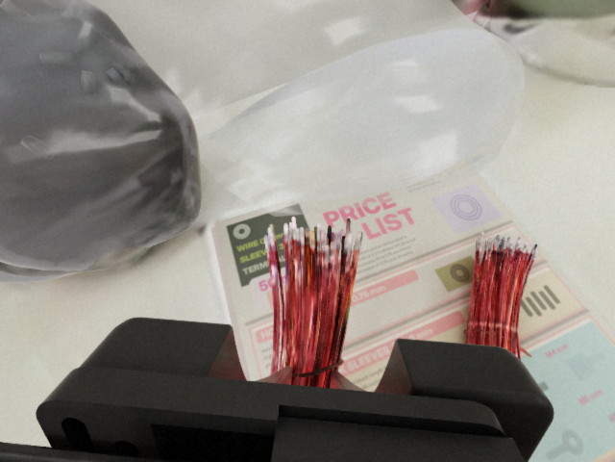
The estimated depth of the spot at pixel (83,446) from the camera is 4 cm.
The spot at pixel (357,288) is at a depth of 27 cm.
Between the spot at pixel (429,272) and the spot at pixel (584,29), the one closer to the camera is the spot at pixel (429,272).
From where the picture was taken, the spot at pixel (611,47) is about 38 cm away.
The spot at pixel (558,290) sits 27 cm from the camera.
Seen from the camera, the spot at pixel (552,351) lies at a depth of 24 cm.
